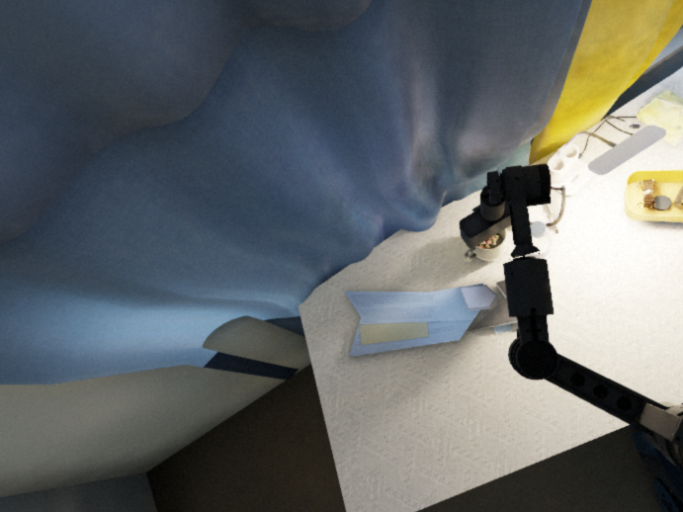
1. Say the depth of the spot at x=403, y=312. Reply in plain English.
The range from the camera to the spot at x=403, y=312 is 1.14 m.
2. Can you see whether the spot at x=173, y=497 or the papers near x=435, y=314 is farther from the camera? Reply in plain English.
For the spot at x=173, y=497 versus the papers near x=435, y=314, the deeper object is the spot at x=173, y=497.
3. How far is the white desk lamp near x=571, y=176 from where the picture was taken? Reply in plain English.
The camera sees the white desk lamp near x=571, y=176 at a depth of 1.12 m.
4. the spot at x=535, y=483 vs the dark strap wristwatch near x=678, y=199, which is further away
Reply in plain English.
For the spot at x=535, y=483 versus the dark strap wristwatch near x=678, y=199, the deeper object is the spot at x=535, y=483.
5. Give me the range from the camera to the spot at x=568, y=370. Reply in plain English.
The camera is separated from the spot at x=568, y=370 by 0.76 m.
6. Check which of the spot at x=58, y=473 and the spot at x=440, y=310 is farther from the camera. Reply in plain English.
As for the spot at x=58, y=473 and the spot at x=440, y=310, the farther away is the spot at x=58, y=473.
